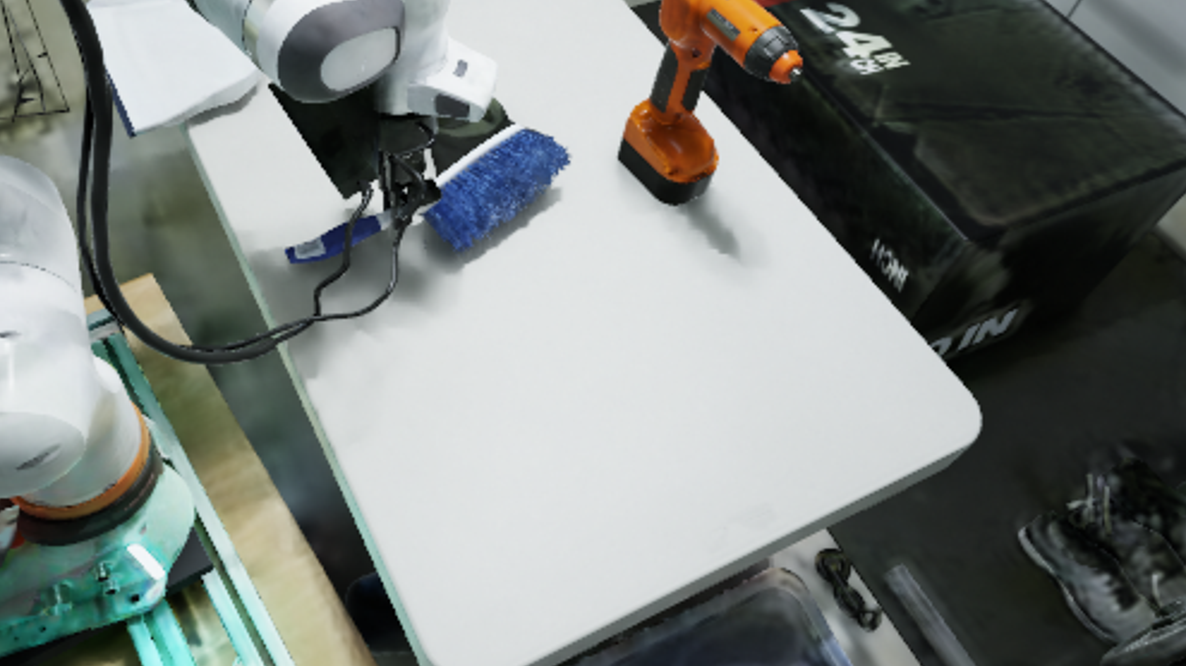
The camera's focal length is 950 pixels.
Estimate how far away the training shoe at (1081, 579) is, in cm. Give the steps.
True size ≈ 11.2 cm
Edge pixels: (1061, 596), (1111, 557)
Size in pixels = √((1111 - 1061)² + (596 - 557)²) = 63 px
Distance = focal length × true size / size in pixels = 950 × 11.2 / 63 = 168.9 cm
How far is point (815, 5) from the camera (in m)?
1.934
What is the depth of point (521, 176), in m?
1.017
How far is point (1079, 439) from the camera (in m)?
1.970
